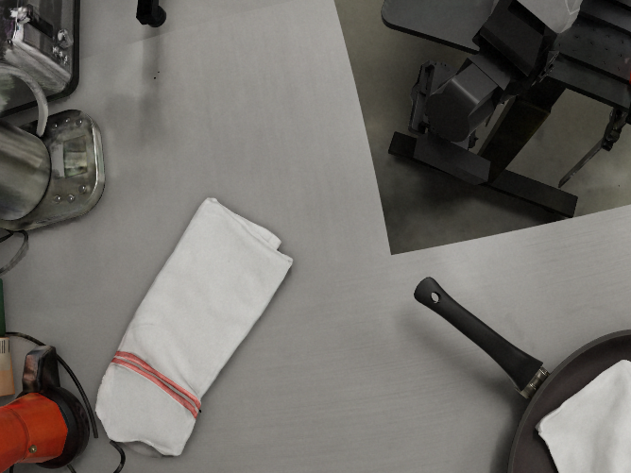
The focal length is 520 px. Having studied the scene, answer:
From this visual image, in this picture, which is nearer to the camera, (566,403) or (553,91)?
(566,403)

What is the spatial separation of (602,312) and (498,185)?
3.076 ft

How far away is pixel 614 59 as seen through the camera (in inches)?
26.25

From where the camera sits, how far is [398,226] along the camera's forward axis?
5.205 feet

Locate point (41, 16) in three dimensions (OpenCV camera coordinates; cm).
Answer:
(-40.1, -32.6, 63.8)

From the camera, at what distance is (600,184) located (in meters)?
1.529

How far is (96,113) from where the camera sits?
0.735 meters

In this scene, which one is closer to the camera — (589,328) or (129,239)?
(589,328)

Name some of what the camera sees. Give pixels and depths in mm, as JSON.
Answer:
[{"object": "white cloth", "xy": [588, 448], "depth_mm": 565}, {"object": "white towel", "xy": [164, 402], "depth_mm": 638}]

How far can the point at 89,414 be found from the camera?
659 millimetres

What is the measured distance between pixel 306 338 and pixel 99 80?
1.671 ft

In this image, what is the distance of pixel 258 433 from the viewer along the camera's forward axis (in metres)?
0.640

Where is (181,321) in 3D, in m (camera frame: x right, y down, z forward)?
(-0.175, 0.114, 0.661)

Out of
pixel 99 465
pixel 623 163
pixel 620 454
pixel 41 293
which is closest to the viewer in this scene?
pixel 620 454

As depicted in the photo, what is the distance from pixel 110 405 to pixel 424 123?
55.7 centimetres

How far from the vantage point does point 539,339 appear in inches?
24.35

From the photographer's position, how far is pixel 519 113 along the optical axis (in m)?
0.994

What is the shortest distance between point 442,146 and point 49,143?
56.8 centimetres
